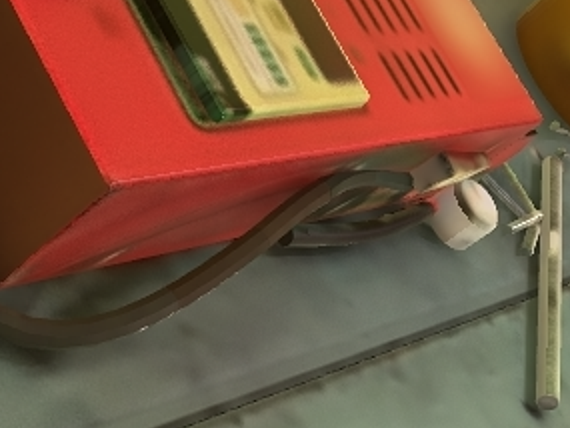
camera-to-surface at (181,233) minus camera-to-surface at (69,175)? 0.068 metres
How much distance separates the camera from the long thin rod @ (547,317)? 0.609 metres
In this picture, how far from the camera is the surface at (405,139)? 0.504 metres
